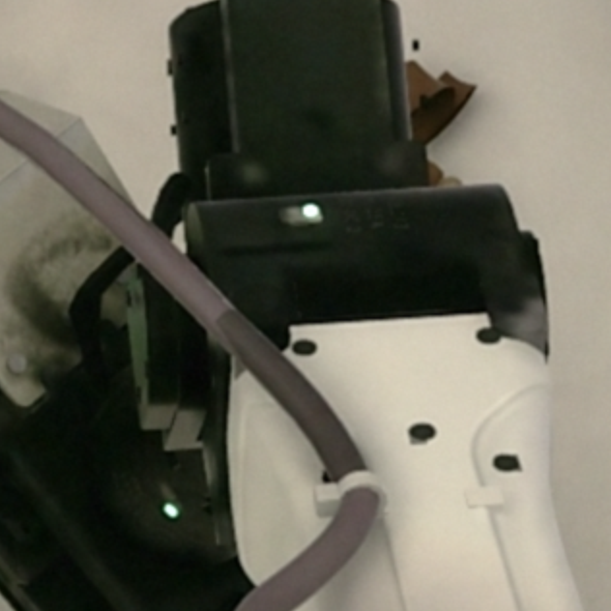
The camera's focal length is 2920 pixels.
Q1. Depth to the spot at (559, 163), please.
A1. 44.5 inches.

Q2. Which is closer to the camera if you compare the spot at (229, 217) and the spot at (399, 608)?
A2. The spot at (399, 608).

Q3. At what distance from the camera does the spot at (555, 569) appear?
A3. 20.5 inches.

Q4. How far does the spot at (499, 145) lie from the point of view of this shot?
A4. 44.6 inches.

